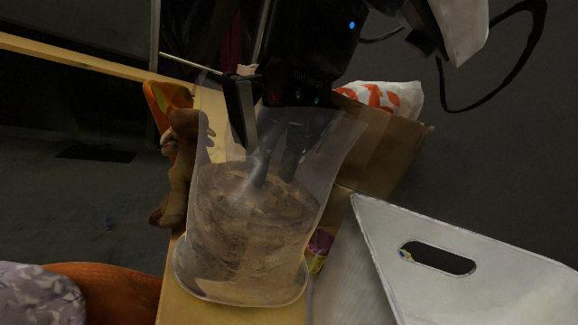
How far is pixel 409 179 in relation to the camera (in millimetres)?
461

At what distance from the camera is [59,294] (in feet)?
0.56

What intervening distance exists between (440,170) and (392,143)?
0.17m

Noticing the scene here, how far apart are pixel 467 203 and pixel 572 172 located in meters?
0.13

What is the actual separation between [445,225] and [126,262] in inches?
49.92

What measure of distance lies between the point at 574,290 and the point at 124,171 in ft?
6.82

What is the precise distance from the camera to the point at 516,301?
23.8cm

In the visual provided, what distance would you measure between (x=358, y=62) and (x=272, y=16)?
0.62 m

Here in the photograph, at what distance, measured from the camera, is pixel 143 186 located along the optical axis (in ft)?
4.54

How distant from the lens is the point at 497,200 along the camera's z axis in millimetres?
327

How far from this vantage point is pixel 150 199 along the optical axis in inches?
50.65

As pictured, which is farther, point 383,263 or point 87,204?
point 87,204

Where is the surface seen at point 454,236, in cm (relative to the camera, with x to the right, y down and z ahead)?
(20.0, 8.9, 21.9)

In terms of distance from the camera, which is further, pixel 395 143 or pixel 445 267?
pixel 445 267

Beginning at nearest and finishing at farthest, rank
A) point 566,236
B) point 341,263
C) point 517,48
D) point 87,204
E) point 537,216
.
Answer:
1. point 341,263
2. point 566,236
3. point 537,216
4. point 517,48
5. point 87,204

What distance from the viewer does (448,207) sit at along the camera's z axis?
0.39 m

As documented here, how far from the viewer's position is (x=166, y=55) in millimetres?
1584

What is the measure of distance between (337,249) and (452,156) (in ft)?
1.21

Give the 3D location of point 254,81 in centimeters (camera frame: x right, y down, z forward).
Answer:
(-2.5, -5.8, 13.0)

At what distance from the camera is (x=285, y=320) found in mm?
216

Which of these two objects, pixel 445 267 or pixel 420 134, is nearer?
pixel 420 134

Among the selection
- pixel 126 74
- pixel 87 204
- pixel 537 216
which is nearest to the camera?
pixel 537 216

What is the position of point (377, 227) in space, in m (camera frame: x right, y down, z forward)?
(0.110, 0.080, 0.225)
